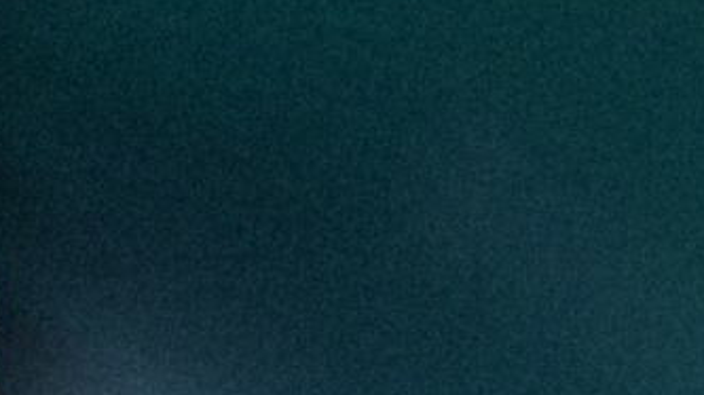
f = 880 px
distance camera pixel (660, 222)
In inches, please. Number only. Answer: 10.1
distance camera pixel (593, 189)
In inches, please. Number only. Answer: 10.4
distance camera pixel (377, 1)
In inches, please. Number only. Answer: 12.3
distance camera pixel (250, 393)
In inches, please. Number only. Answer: 8.4
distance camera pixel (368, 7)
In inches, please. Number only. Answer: 12.2
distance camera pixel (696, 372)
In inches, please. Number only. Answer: 8.9
